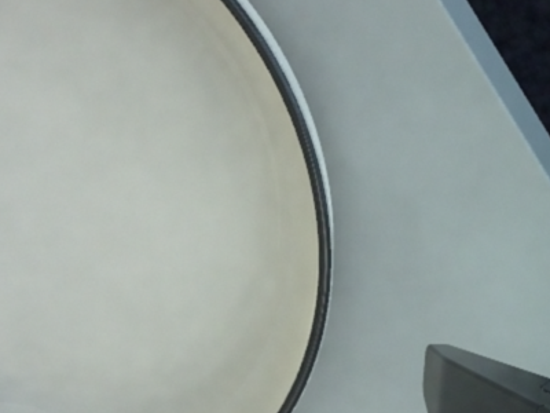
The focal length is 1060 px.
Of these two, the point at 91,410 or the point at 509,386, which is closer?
the point at 509,386

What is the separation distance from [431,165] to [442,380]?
0.274 ft

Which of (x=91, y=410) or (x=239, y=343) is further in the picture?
(x=91, y=410)

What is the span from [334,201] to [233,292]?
0.037m

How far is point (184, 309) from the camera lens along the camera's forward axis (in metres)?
0.287

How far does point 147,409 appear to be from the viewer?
0.982 ft

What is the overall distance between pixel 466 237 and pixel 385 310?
0.098ft

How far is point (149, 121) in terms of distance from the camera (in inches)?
10.69

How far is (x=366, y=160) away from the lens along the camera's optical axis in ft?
0.865

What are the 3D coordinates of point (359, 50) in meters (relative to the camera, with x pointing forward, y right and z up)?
(0.255, 0.020, 0.037)

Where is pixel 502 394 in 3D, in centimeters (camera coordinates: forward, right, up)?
(15.9, 3.4, -2.8)

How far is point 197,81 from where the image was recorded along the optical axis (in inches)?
10.38

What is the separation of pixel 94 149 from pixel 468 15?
10.2 cm

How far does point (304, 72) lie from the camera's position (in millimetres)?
261

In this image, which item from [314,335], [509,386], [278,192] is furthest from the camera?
[278,192]

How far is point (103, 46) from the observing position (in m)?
0.268

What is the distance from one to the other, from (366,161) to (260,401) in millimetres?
67

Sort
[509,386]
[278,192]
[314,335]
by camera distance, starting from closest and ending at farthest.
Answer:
[509,386] → [314,335] → [278,192]

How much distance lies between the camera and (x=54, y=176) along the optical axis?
286 mm

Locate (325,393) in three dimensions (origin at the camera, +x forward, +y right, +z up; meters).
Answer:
(0.290, 0.014, -0.051)

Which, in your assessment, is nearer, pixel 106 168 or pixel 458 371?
pixel 458 371

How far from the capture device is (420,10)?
0.812ft
